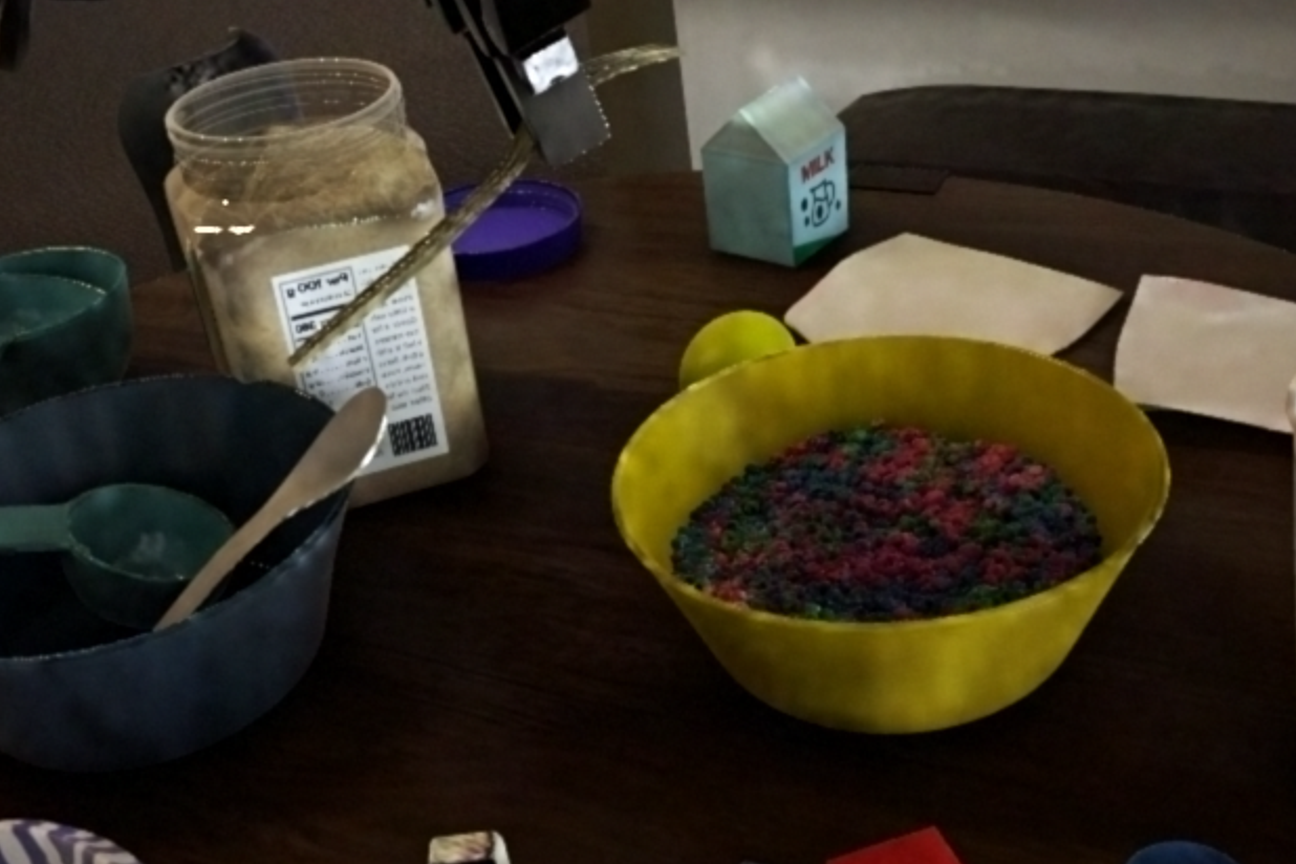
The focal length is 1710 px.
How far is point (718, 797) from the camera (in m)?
0.520
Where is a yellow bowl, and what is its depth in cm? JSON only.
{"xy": [951, 667], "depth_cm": 49.5}
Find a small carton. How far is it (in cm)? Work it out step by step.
Pixel: (781, 183)
Edge pixels: (770, 90), (778, 264)
Apparent span = √((778 − 770)² + (264 − 90)²) = 174 px
True span ≈ 8.2 cm
Depth = focal length × true span ÷ apparent span = 1710 × 8.2 ÷ 174 = 80.6 cm
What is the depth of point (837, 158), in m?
0.830
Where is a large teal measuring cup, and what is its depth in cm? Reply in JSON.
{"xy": [24, 368], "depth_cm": 73.0}
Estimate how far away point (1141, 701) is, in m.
0.536
